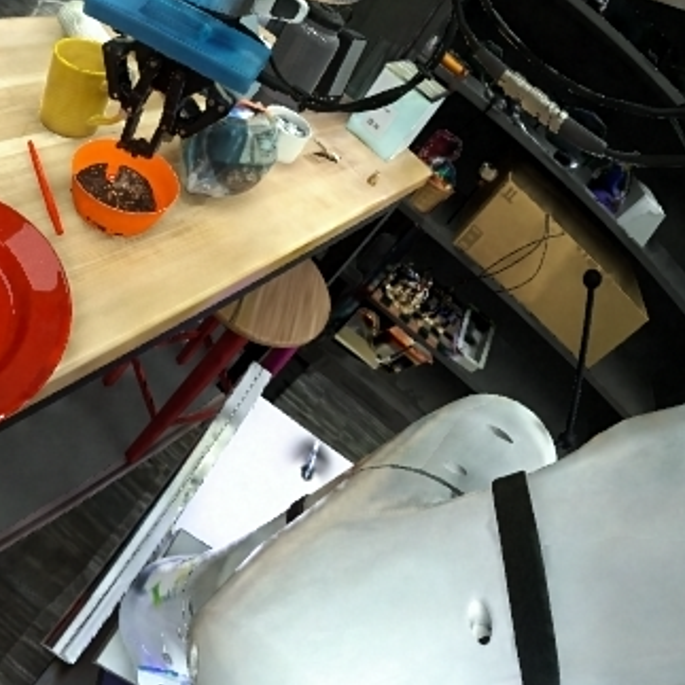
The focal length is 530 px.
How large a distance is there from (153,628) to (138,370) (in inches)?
38.52

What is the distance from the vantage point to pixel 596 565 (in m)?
0.148

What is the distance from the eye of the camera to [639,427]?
0.177m

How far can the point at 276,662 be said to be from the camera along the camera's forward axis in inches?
6.18

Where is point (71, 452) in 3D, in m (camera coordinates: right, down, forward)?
(-0.705, 0.315, 1.252)

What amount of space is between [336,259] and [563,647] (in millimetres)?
1132

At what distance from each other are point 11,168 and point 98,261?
0.156 m

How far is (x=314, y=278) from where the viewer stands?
117.2cm

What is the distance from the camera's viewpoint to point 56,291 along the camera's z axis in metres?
0.398

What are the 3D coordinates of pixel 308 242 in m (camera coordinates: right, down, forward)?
(-0.044, -0.132, 0.690)

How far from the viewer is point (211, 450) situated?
0.576 meters

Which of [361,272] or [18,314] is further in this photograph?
[361,272]

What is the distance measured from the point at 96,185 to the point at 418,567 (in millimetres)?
506

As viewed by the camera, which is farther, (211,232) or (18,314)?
(211,232)

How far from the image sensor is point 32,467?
3.813 feet

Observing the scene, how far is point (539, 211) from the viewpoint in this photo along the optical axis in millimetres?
1383

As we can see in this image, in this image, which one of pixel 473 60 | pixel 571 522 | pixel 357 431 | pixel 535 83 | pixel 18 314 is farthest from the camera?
pixel 357 431

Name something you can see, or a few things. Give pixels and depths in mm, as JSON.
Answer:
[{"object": "yellow mug", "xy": [81, 98], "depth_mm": 489}, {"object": "stool", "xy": [276, 317], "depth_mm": 1033}, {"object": "orange container", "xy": [153, 166], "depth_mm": 538}]
